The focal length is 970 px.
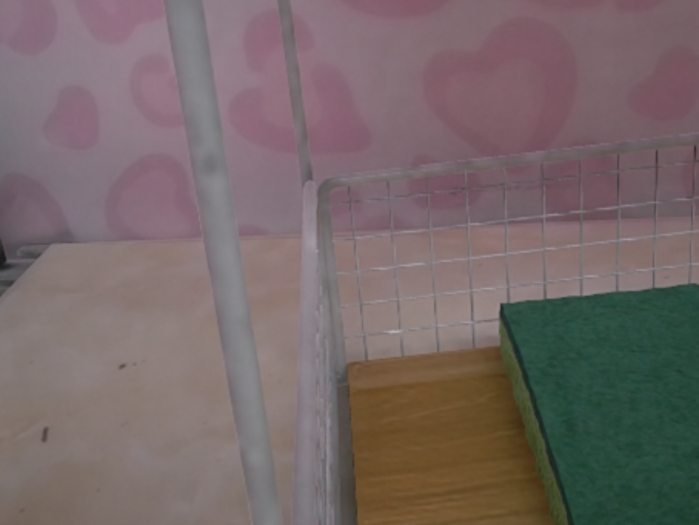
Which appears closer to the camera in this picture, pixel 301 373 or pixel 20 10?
pixel 301 373

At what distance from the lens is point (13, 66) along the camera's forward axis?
49.6 centimetres

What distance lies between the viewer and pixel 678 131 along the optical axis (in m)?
0.458

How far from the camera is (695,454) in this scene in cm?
25.3

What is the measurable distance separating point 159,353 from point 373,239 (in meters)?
0.121

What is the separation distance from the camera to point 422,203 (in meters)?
0.494

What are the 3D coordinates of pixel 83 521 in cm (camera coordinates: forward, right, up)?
(30.9, -8.2, -8.0)

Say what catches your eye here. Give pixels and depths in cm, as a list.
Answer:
- green cleaning sponge [652, 467]: 25.2 cm

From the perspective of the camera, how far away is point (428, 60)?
0.461 metres

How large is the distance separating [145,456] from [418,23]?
237 mm

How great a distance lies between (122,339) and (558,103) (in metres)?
0.228

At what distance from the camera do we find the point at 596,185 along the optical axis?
0.476 meters

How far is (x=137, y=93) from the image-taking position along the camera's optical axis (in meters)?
0.492

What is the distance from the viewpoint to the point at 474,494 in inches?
10.90

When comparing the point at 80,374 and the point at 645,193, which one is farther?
the point at 645,193

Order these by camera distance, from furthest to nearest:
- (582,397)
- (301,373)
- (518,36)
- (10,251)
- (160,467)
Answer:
1. (10,251)
2. (518,36)
3. (160,467)
4. (582,397)
5. (301,373)

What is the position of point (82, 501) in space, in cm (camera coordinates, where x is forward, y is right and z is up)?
(31.8, -8.5, -7.6)
